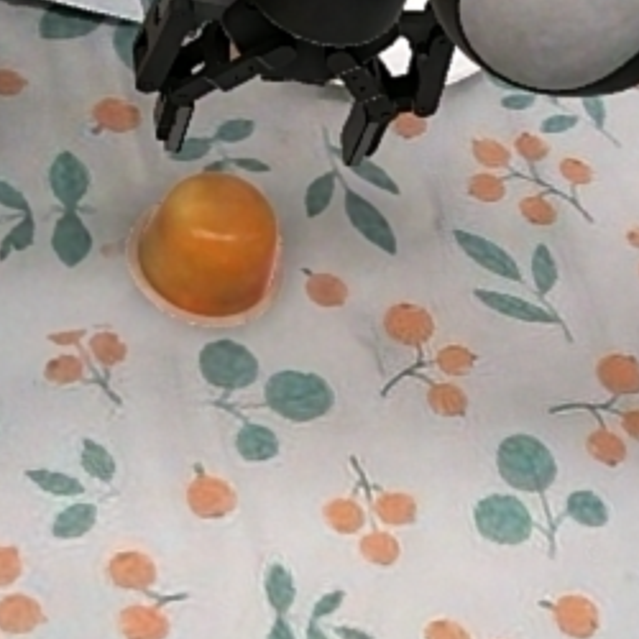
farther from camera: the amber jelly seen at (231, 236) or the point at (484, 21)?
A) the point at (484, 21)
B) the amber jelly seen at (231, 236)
B) the amber jelly seen at (231, 236)
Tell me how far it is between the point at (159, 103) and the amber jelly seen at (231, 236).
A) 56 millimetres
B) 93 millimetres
B) 93 millimetres
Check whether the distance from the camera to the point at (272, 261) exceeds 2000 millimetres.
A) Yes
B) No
B) No
